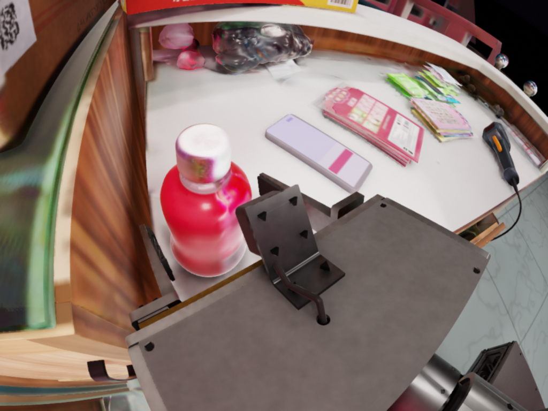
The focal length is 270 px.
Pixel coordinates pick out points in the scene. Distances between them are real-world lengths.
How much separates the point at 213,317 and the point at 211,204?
0.287 ft

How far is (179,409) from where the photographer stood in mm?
67

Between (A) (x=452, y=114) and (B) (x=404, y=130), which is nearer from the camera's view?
(B) (x=404, y=130)

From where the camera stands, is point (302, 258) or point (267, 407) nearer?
point (267, 407)

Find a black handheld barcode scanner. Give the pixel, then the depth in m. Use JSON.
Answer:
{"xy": [493, 134], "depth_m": 0.521}

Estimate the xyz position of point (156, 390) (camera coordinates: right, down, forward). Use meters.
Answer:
(-0.042, 0.066, 0.072)

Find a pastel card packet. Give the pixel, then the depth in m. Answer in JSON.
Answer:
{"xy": [442, 113], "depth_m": 0.525}

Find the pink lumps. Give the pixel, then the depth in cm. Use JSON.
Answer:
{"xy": [183, 35], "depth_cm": 41.3}

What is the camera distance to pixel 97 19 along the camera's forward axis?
238 mm

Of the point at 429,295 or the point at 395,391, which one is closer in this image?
the point at 395,391

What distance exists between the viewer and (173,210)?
172 mm

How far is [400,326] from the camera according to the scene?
87 millimetres

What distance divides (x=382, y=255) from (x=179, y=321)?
97mm

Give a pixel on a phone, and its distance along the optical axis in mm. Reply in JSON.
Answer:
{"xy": [316, 156], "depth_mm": 357}

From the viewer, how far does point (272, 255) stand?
0.359 ft

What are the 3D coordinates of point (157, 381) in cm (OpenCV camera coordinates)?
(-4.2, 6.4, 7.5)

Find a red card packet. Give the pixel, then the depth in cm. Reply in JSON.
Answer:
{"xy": [343, 104], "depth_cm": 44.4}

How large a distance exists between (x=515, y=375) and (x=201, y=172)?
109.5cm

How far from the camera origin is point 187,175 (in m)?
0.157

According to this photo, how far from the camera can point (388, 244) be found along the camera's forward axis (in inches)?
4.93

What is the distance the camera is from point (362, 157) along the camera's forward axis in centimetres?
37.8

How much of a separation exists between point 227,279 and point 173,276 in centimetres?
5.3
